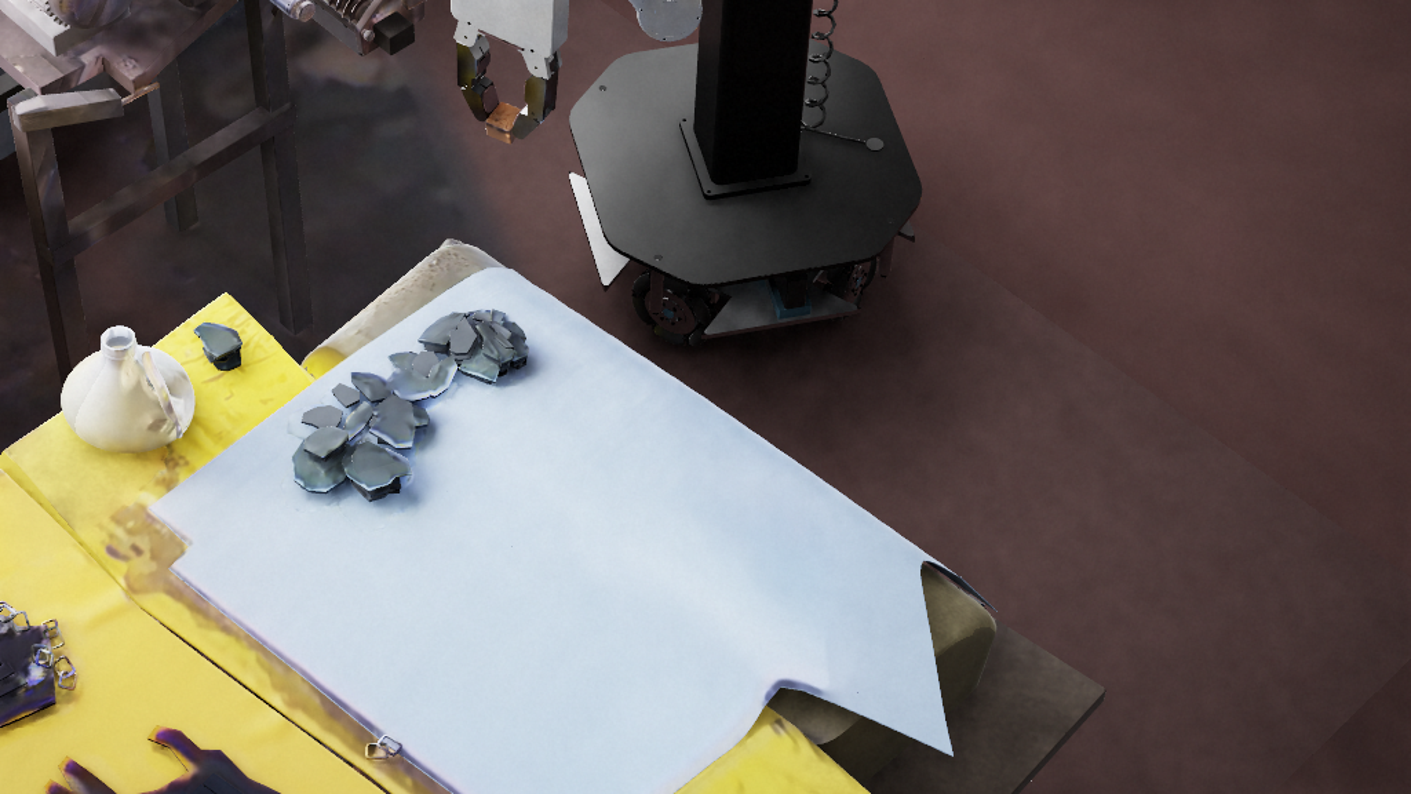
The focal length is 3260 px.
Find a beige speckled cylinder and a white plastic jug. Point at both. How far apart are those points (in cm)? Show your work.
Beige speckled cylinder: at (459, 261), depth ≈ 432.0 cm
White plastic jug: at (112, 379), depth ≈ 402.4 cm
Gap across the image ≈ 43.6 cm
Depth gap = 432.0 − 402.4 = 29.6 cm
Straight-line distance = √(gap across the image² + depth gap²) = √(43.6² + 29.6²) = 52.7 cm
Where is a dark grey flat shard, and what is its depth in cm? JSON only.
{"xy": [393, 415], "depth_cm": 409.9}
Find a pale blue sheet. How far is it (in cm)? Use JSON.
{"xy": [539, 568], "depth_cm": 397.6}
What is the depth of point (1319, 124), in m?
5.69
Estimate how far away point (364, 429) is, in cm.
410.4
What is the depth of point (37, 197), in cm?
463.6
